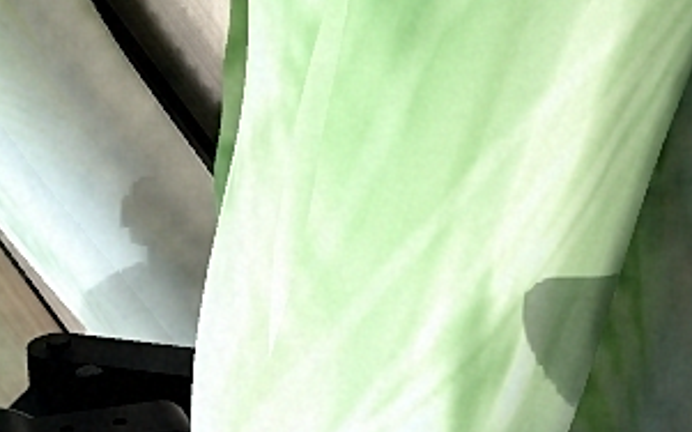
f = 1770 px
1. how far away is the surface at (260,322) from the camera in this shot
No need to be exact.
9 inches
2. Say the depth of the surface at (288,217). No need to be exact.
8 inches
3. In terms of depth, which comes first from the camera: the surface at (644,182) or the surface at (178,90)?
The surface at (644,182)
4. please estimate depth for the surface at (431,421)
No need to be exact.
8 inches
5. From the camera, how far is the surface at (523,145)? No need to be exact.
7 inches
